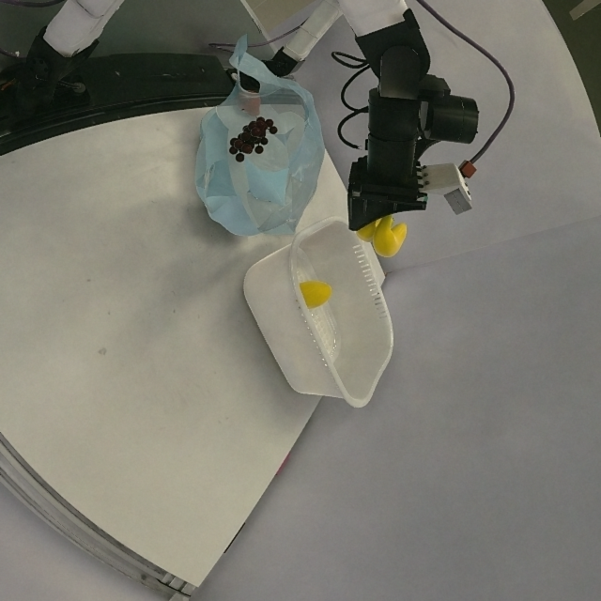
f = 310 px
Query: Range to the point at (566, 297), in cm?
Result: 52 cm.
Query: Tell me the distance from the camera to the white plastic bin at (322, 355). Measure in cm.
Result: 48 cm.
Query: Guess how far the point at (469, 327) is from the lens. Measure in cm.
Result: 65 cm.
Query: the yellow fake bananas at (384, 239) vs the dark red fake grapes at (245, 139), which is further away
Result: The dark red fake grapes.
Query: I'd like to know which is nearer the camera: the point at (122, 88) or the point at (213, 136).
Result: The point at (122, 88).
